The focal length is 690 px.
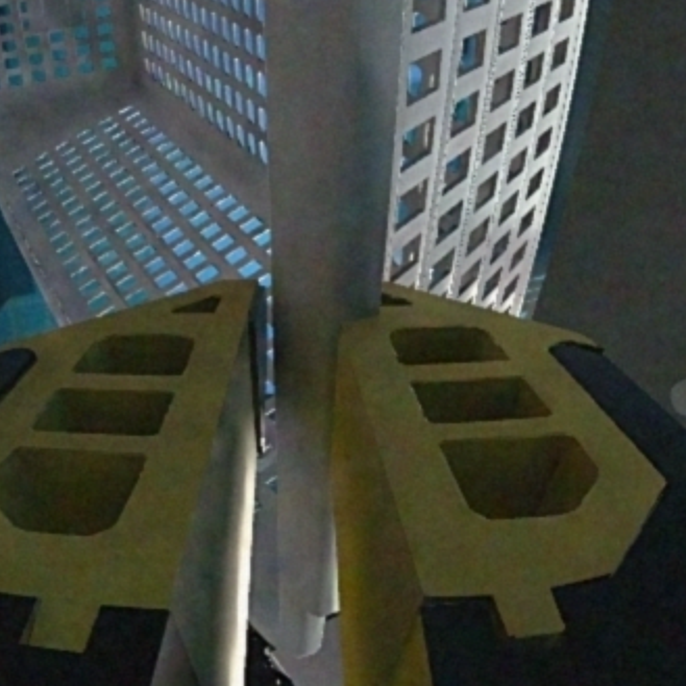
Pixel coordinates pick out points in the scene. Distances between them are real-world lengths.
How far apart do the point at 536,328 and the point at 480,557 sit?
1.49 inches

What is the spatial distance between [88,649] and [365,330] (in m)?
0.05

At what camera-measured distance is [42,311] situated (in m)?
0.59

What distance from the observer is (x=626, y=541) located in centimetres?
3.8

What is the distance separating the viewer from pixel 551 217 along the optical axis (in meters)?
0.84

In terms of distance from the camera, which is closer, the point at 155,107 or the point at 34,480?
the point at 34,480

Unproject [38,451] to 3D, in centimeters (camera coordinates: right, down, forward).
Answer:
(-2.3, 0.9, 4.8)

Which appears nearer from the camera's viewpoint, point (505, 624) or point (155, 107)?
point (505, 624)

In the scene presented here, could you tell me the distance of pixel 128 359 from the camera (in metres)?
0.07

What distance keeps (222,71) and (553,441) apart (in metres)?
0.27

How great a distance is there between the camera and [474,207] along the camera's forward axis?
127 millimetres

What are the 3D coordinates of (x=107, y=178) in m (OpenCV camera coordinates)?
(-0.116, -0.079, 0.316)

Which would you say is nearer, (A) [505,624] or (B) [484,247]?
(A) [505,624]

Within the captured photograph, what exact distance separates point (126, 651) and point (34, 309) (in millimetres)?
620

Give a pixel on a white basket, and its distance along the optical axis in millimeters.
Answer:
[326, 55], 54 millimeters

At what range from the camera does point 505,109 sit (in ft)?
0.38

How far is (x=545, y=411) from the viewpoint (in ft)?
0.18

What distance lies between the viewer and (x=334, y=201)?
0.06m
